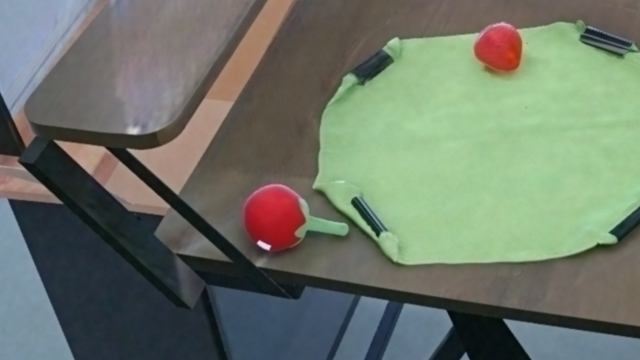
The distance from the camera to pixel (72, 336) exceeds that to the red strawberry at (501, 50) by 43 centimetres.
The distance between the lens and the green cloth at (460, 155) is 111 centimetres.
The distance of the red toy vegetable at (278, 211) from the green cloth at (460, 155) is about 18 centimetres.
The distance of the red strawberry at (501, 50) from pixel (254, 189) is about 25 centimetres.
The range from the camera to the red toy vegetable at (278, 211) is 102 centimetres.
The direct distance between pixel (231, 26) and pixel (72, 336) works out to 66 centimetres.
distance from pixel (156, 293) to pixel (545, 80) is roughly 54 centimetres
